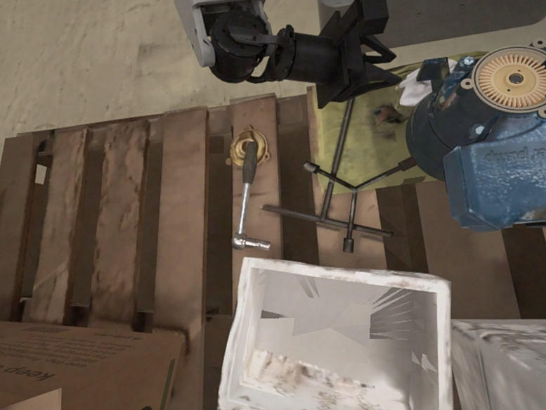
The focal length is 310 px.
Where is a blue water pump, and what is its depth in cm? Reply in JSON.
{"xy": [528, 150], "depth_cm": 30.2}
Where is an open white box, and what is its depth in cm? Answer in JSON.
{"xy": [303, 318], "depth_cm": 47.4}
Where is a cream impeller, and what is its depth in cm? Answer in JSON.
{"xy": [519, 94], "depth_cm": 31.9}
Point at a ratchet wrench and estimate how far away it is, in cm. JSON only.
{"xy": [242, 240], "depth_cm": 52.6}
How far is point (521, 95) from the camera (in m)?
0.32
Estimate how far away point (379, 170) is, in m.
0.51
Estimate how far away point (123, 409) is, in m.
0.40
